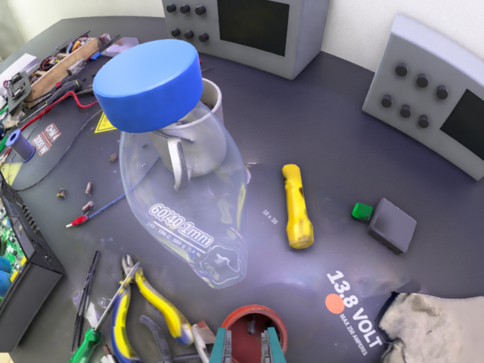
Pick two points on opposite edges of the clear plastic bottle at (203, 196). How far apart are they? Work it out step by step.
Actual span ~ 4.3 cm
Endpoints: (140, 222), (246, 180)
Apparent span = sqrt((246 - 140)**2 + (222 - 180)**2) = 114 px
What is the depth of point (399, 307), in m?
0.189
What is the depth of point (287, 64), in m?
0.369
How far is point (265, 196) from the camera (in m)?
0.273
